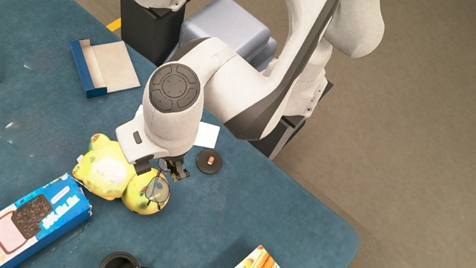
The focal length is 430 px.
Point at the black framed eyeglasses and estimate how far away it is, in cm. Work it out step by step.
Position in the image: (161, 190)
Edge pixels: (150, 180), (169, 188)
Apparent size = sqrt((169 - 150)**2 + (188 - 180)**2) = 21 px
Real size ~ 4.3 cm
Distance = focal length * real size / apparent size = 430 * 4.3 / 21 = 88.0 cm
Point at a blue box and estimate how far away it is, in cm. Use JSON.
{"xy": [106, 69], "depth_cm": 111.5}
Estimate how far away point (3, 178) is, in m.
0.926
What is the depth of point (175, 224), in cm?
96.0
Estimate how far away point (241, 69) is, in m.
0.630
